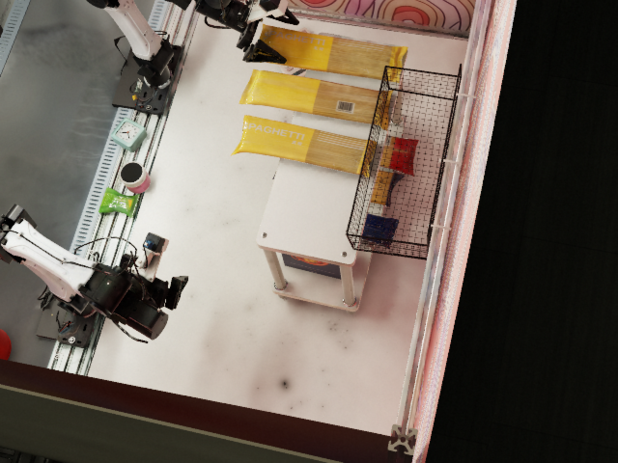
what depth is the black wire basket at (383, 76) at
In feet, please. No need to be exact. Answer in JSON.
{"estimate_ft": 6}
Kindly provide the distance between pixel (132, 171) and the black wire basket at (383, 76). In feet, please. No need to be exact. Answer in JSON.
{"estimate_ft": 2}
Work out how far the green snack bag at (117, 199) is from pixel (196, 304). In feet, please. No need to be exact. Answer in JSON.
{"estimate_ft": 1}
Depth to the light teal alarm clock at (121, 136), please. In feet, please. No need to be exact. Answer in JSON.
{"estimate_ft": 7}
